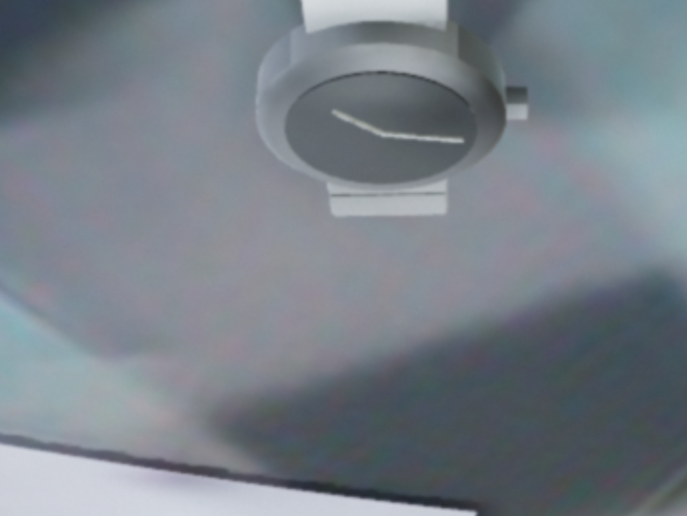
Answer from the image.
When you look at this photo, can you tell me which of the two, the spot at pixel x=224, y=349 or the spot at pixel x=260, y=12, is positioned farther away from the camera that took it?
Looking at the spot at pixel x=224, y=349 and the spot at pixel x=260, y=12, the one further back is the spot at pixel x=224, y=349.

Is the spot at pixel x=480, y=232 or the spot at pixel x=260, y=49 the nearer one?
Of the spot at pixel x=260, y=49 and the spot at pixel x=480, y=232, the one nearer the lens is the spot at pixel x=260, y=49.

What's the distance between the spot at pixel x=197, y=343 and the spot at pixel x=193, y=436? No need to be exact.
Measured in 3D, the distance from the spot at pixel x=197, y=343 to the spot at pixel x=193, y=436 is 4 centimetres.

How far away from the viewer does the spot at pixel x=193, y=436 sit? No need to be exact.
The range from the camera to the spot at pixel x=193, y=436 is 30 centimetres.

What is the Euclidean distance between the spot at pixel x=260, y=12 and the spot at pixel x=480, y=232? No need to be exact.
Between the spot at pixel x=260, y=12 and the spot at pixel x=480, y=232, the distance is 6 centimetres.

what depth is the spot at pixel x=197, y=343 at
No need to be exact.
From the viewpoint of this photo, the spot at pixel x=197, y=343 is 27 centimetres away.

